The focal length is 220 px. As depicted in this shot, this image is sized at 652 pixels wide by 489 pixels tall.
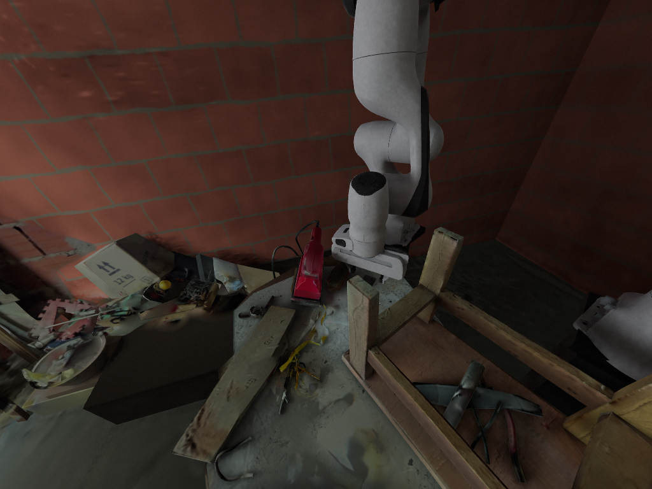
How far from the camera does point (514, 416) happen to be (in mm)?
374

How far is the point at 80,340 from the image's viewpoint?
1230 millimetres

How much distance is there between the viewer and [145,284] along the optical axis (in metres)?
1.22

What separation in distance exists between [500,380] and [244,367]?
0.52m

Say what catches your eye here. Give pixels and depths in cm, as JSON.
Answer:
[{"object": "wooden board", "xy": [228, 393], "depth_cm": 43.6}, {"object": "pink foam mat", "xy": [51, 311], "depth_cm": 131.3}, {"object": "white bowl", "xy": [75, 349], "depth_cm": 122.7}, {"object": "grey-blue blade", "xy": [523, 404], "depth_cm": 36.5}, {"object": "printed cardboard box", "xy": [133, 272], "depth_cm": 121.5}]

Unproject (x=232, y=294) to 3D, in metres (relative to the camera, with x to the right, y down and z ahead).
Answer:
(-0.632, 0.337, 1.452)

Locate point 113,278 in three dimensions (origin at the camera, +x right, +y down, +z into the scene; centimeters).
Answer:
(-116.5, 18.7, 118.3)

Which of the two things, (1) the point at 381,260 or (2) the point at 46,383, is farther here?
(2) the point at 46,383

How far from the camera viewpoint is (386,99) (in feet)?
1.27

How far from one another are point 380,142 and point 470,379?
22.90 inches

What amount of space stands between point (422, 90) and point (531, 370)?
34.66 inches

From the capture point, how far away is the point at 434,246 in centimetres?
42.3

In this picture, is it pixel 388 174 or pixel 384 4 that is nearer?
pixel 384 4

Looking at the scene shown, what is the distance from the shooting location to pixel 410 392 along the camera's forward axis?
1.022ft

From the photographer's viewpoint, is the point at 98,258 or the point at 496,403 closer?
the point at 496,403

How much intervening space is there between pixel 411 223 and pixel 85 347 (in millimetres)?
1887

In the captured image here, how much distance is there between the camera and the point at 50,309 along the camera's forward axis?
4.313 feet

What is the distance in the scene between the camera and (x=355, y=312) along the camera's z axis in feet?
1.10
